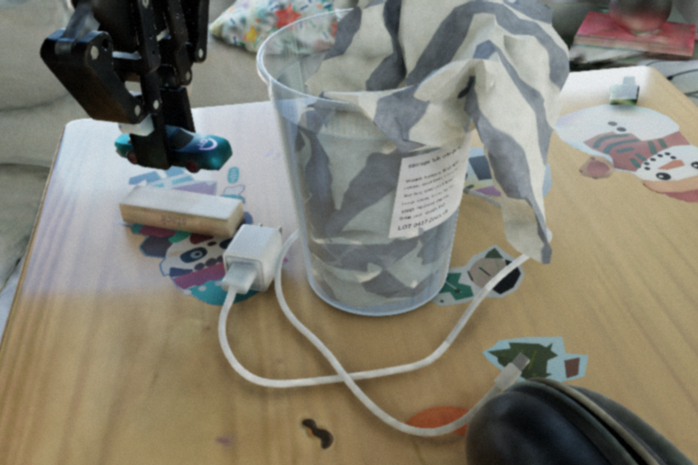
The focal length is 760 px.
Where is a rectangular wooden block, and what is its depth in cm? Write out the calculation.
Location: (181, 212)
Opposite edges: (121, 201), (242, 220)
Size in pixels = √((242 - 121)² + (220 - 201)²) = 122 px
Actual size ≈ 8.0 cm
Depth = focal length · actual size / size in pixels = 760 · 8.0 / 122 = 49.8 cm
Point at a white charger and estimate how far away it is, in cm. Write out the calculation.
Location: (250, 243)
Opposite edges: (223, 254), (276, 262)
Size in pixels = √((276 - 223)² + (262 - 254)²) = 54 px
Actual size ≈ 3.2 cm
Depth = focal length · actual size / size in pixels = 760 · 3.2 / 54 = 45.0 cm
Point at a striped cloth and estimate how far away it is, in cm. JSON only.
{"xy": [484, 76], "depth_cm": 30.7}
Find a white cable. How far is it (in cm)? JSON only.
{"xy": [512, 375], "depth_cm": 34.4}
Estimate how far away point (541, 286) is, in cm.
44.1
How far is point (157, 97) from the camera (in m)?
0.430
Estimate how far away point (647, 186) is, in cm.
51.8
